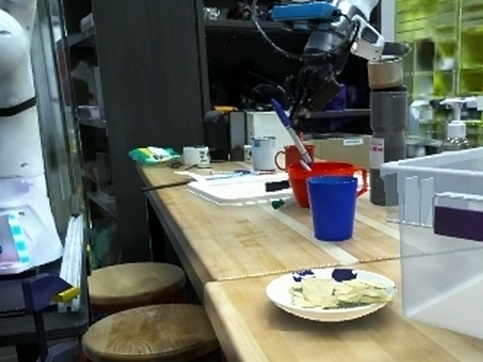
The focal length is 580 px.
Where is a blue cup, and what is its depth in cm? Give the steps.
Location: (329, 214)
Opposite edges: (310, 208), (356, 208)
Span in the image = 356 − 310 = 46 px
Physical span ≈ 7.2 cm
Distance from the camera = focal length × physical span / span in the image = 580 × 7.2 / 46 = 90.8 cm
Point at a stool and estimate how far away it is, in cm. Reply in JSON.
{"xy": [109, 343], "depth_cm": 127.9}
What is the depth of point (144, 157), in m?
1.930
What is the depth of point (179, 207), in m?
1.226
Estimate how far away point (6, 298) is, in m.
0.822
